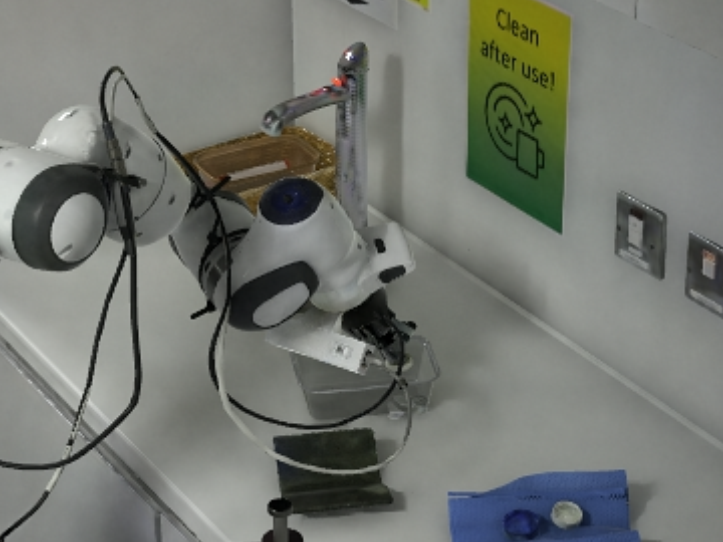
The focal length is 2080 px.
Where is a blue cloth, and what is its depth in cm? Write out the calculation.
Pixel: (476, 534)
Edge pixels: (449, 523), (628, 505)
Size in pixels = sqrt((628 - 449)^2 + (523 - 505)^2) = 180 px
True size: about 19.6 cm
Depth = focal length * true size / size in pixels = 2080 * 19.6 / 180 = 226.5 cm
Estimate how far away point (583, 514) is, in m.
2.281
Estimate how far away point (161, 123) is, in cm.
300.8
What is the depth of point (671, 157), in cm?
234.4
